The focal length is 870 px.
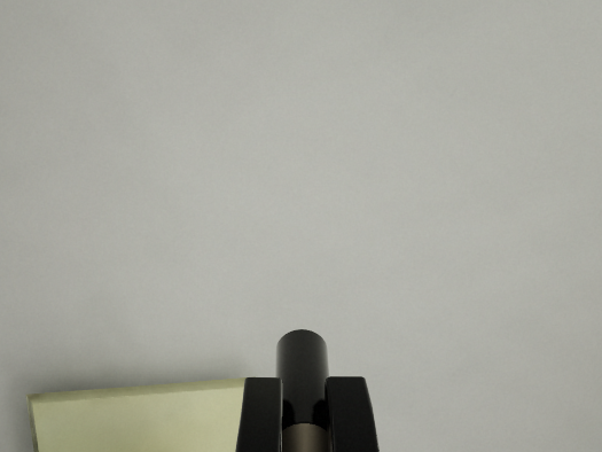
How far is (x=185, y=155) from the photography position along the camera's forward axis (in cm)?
27.7

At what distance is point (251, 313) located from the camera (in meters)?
0.28

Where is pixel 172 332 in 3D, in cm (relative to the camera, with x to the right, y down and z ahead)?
(-4.2, 3.5, 28.6)

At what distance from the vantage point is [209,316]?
0.28 m

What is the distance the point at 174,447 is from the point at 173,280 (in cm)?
5.4

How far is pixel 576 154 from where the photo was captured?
0.28 metres

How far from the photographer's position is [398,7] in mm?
270

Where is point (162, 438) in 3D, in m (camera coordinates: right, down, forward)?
(-0.045, 0.069, 0.280)

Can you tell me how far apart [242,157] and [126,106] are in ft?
0.13

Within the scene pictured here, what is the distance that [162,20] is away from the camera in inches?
10.62

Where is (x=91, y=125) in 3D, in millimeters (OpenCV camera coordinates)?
(-66, -32, 275)

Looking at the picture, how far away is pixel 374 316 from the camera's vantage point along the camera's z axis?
11.23 inches

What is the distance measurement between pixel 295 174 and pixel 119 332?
78 millimetres

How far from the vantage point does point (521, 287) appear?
284 millimetres

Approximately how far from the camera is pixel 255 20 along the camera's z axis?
10.63 inches

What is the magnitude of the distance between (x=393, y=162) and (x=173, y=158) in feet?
0.23

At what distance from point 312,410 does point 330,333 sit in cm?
13.3

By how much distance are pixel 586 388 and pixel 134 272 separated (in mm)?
153
